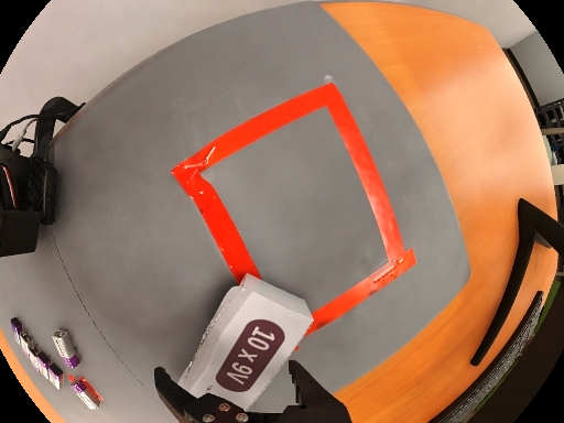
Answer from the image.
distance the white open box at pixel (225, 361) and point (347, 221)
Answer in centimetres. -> roughly 14.2 cm
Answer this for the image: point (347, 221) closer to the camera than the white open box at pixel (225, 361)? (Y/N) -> N
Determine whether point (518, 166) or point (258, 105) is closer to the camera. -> point (258, 105)
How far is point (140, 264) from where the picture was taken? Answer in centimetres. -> roughly 15.3 cm
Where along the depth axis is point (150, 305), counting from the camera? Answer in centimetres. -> roughly 15.3 cm
